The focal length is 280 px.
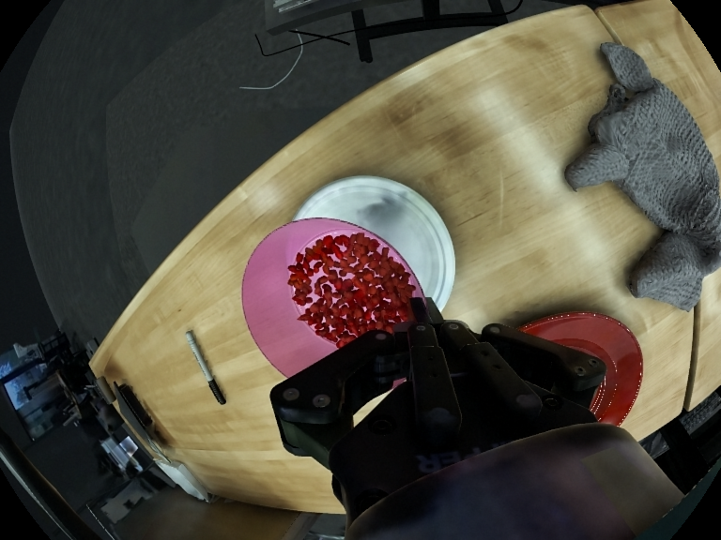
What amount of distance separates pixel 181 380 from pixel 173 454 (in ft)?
1.550

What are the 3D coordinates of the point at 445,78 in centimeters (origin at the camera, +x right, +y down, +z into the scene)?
(7.5, -16.9, 20.2)

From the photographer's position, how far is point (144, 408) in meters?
0.562

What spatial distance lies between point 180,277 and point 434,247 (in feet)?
1.124

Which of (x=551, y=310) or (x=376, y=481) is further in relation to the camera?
(x=551, y=310)

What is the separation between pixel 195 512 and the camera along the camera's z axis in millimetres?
556

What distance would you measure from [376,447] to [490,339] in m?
0.072

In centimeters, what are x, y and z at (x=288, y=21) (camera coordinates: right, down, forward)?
(-12.1, -42.1, 33.7)

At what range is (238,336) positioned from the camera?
0.346 meters

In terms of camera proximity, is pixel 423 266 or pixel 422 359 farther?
pixel 423 266

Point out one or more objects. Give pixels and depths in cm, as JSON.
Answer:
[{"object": "grey cloth", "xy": [649, 160], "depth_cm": 14.5}]

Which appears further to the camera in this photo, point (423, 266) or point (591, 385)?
point (423, 266)

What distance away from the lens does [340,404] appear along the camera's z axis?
0.079 meters

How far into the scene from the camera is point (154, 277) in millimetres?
371

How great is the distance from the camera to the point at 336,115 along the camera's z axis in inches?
9.34

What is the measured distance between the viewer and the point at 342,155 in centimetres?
24.7

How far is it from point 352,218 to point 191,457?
2.585ft

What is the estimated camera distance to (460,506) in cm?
2.8
